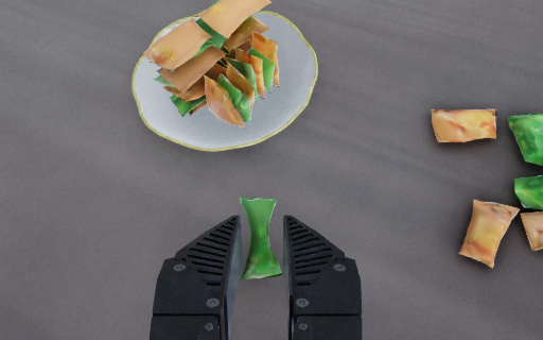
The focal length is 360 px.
For the green candy at x=267, y=264 and the orange candy at x=489, y=224, which is farther from the camera? -> I'd go with the orange candy.
distance camera point x=373, y=107
(Unit: inches) No need to be exact. -> Close to 12 in.
please estimate depth for point x=71, y=330
(Unit: inches) No need to be exact. -> About 10 in.
Is point x=338, y=66 located more distant from the camera compared to point x=384, y=302? -> Yes
is the camera less than 2 in away from point x=198, y=315 -> No
Quick sanity check: point x=408, y=310 more than 20 in out from the camera? -> No
